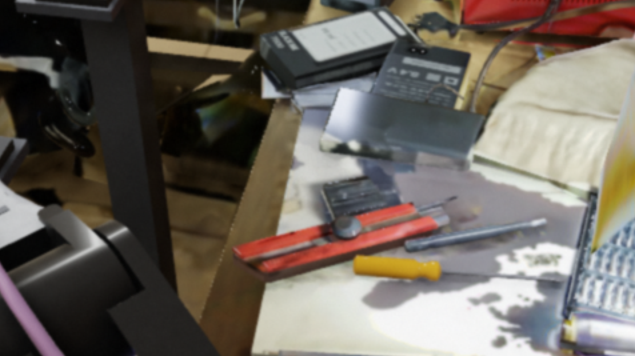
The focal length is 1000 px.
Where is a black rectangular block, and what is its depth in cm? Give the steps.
Position in the image: (338, 50)
Endpoints: (269, 65), (414, 32)
Apparent size = √((414 − 269)² + (65 − 32)²) = 149 px
Actual size ≈ 14.3 cm
Distance = focal length × actual size / apparent size = 1000 × 14.3 / 149 = 96.0 cm
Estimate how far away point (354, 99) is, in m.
0.802
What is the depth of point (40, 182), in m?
1.887
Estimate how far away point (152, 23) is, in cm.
139.3
